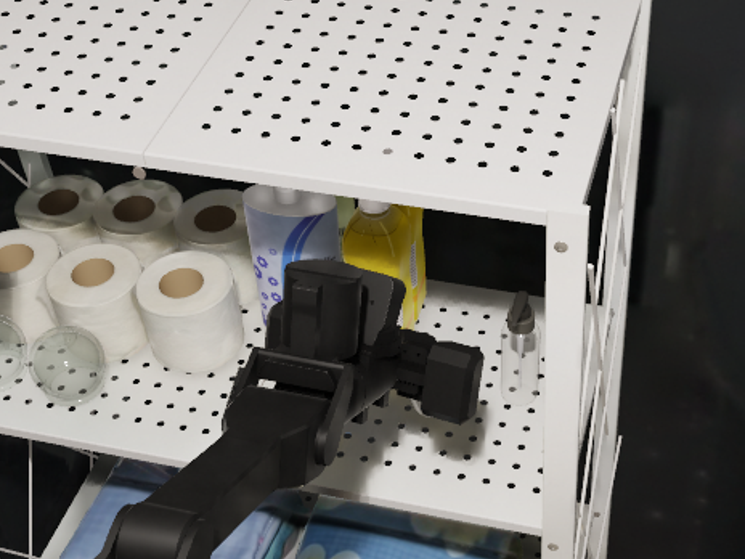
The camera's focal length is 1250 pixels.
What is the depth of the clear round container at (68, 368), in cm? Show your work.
True size ≈ 8.6 cm
Opposite edges: (66, 326), (66, 406)
Apparent size = 406 - 326 = 80 px
Depth = focal length × true size / apparent size = 1250 × 8.6 / 80 = 134.4 cm
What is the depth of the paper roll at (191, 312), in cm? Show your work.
True size ≈ 13.2 cm
Opposite edges: (176, 252), (206, 370)
Apparent size = √((206 - 176)² + (370 - 252)²) = 122 px
Depth = focal length × true size / apparent size = 1250 × 13.2 / 122 = 135.2 cm
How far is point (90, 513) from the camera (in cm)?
151.8
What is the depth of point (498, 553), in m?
1.51
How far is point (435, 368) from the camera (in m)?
0.99
